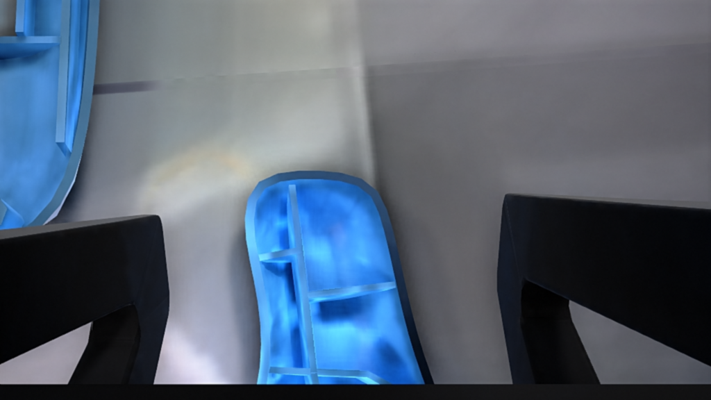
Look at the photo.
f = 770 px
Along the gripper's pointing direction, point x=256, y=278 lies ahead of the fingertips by 1.4 cm.
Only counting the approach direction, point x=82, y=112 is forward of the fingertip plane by 1.6 cm.
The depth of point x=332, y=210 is 13.4 cm.
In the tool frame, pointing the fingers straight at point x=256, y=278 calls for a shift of 1.3 cm left and 1.2 cm down.
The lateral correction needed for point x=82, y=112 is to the left.
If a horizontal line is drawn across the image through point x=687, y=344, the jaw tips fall above it.
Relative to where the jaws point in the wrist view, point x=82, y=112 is 1.5 cm up.
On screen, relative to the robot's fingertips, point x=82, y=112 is higher.
